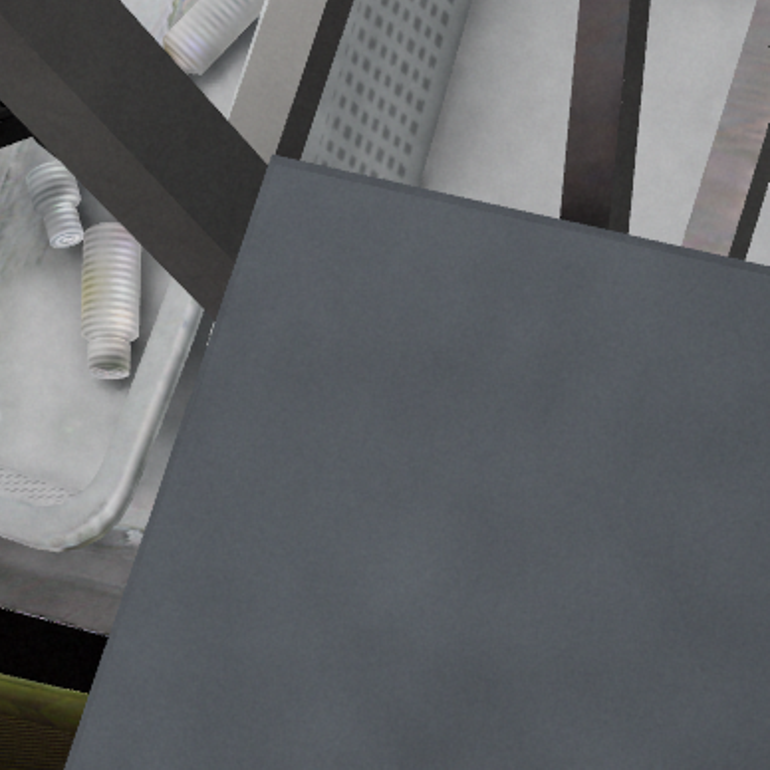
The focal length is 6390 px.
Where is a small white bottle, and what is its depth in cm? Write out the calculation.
Location: (56, 205)
Endpoints: (44, 162), (71, 245)
Span in pixels = √((71 - 44)² + (245 - 162)²) = 87 px
Real span ≈ 4.3 cm
Depth = focal length · real span / span in pixels = 6390 · 4.3 / 87 = 315.8 cm
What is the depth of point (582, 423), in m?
1.925
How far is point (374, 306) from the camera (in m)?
1.964
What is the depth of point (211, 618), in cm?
194.8
